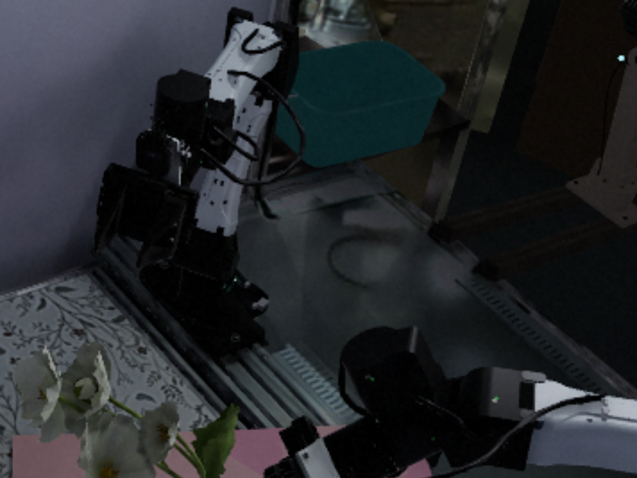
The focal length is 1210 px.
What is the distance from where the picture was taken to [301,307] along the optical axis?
71.08 inches

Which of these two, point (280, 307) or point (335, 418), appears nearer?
point (335, 418)

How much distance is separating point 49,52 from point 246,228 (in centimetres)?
47.5

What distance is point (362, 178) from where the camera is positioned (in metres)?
2.105

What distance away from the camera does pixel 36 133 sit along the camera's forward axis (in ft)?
5.461

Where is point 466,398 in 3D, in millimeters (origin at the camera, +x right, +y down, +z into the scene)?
(129, 140, 1072)

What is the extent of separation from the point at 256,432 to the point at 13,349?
13.82 inches

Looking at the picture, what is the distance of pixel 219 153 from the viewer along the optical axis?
1.366m

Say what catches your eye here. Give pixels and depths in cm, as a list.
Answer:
- white poppy spray (122, 468): 91.1 cm

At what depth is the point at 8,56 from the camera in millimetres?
1557

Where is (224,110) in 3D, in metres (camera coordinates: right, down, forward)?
(-0.109, -0.149, 1.394)

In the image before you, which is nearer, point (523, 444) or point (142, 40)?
point (523, 444)

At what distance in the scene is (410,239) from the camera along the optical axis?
1.995 m

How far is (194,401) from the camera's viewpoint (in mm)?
1619

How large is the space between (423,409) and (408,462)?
0.051 meters

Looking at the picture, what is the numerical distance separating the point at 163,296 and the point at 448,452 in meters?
0.768

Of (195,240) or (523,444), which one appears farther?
(195,240)

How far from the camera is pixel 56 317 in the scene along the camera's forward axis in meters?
1.700
